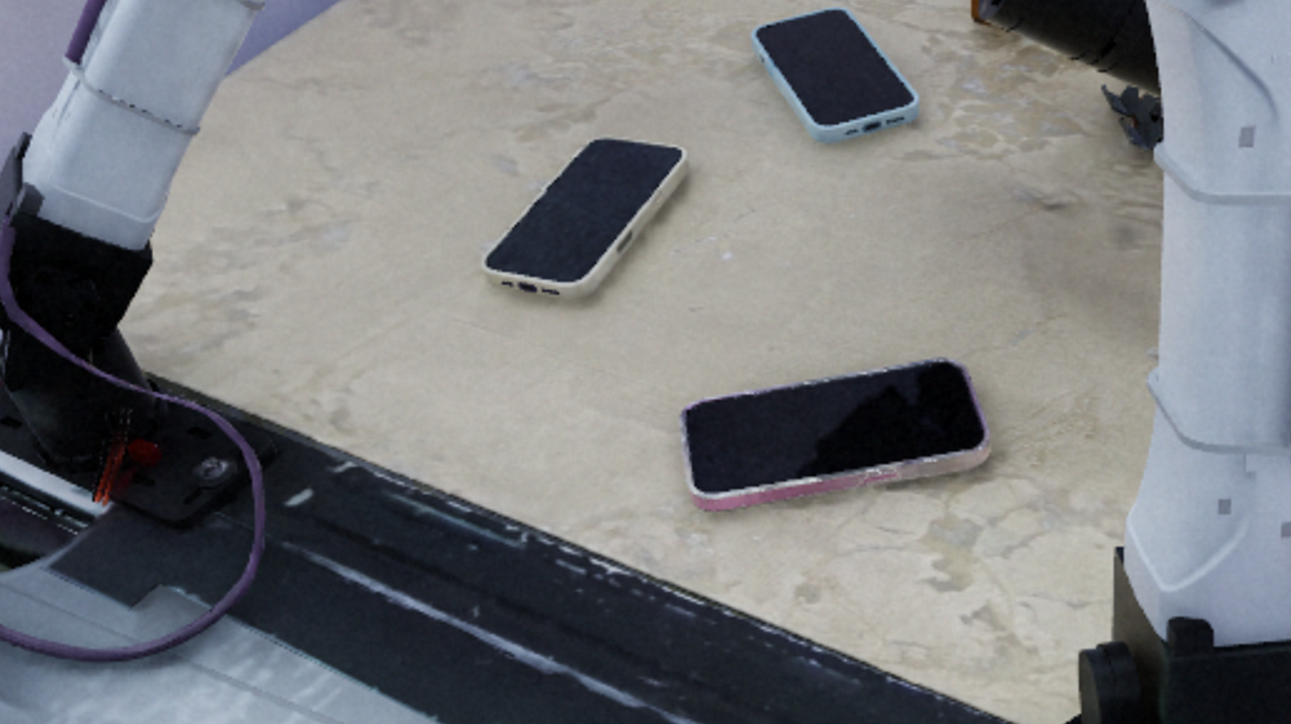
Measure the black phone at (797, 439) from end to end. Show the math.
Real size ≈ 15.0 cm
Endpoints: (684, 459), (980, 409)
Apparent size = √((980 − 684)² + (459 − 409)²) = 300 px
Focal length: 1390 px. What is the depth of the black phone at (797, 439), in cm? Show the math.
Depth = focal length × real size / apparent size = 1390 × 15.0 / 300 = 69.5 cm
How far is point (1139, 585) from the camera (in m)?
0.422
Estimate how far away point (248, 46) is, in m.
1.113
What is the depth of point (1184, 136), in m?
0.352
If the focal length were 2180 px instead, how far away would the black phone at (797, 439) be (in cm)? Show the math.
Depth = focal length × real size / apparent size = 2180 × 15.0 / 300 = 109.0 cm
